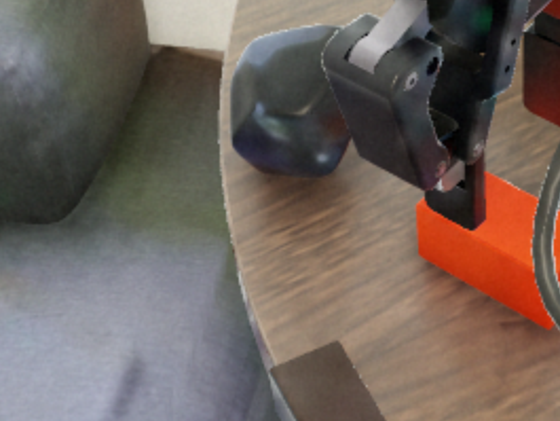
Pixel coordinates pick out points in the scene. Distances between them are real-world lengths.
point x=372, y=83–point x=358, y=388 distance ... 16 centimetres
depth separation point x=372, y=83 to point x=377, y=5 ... 25 centimetres
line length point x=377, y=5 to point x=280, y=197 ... 11 centimetres
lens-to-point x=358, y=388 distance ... 61 centimetres
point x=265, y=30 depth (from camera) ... 74 centimetres
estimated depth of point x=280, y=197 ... 68 centimetres
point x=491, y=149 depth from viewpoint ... 68 centimetres
